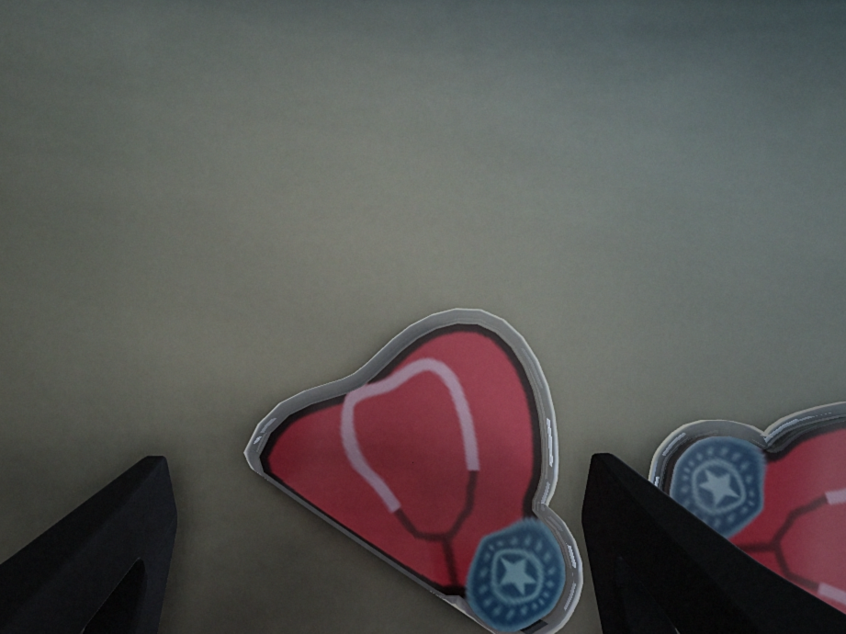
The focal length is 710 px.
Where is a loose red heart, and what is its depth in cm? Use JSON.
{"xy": [381, 448], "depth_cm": 12.0}
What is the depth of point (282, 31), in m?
0.134
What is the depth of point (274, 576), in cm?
12.0
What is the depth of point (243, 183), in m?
0.130
